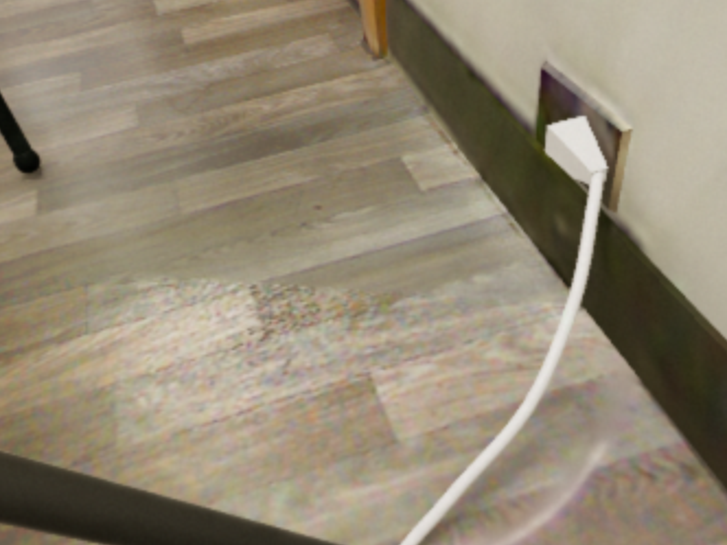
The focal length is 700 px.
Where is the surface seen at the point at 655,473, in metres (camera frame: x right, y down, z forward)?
(0.194, 0.134, 0.461)

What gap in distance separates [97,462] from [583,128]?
1.388 feet

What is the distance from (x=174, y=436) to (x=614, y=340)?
1.128 ft

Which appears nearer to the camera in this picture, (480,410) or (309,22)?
(480,410)

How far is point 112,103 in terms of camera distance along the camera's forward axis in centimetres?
91.1

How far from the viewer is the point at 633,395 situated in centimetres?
50.7

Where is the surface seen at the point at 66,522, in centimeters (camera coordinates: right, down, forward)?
(-8.6, 7.2, 20.2)

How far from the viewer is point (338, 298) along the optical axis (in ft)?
2.001

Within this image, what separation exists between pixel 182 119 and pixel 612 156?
1.853 feet

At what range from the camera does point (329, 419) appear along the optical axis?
0.520 m

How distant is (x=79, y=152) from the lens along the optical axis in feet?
2.734

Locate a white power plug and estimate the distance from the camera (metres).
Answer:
[572,147], 0.468 metres

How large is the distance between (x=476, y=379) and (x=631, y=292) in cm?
13.0

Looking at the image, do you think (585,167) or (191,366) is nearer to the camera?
(585,167)

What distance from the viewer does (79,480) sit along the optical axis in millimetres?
207

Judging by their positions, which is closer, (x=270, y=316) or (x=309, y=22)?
(x=270, y=316)

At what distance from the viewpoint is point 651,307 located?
1.567 feet

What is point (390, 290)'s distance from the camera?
2.004 ft
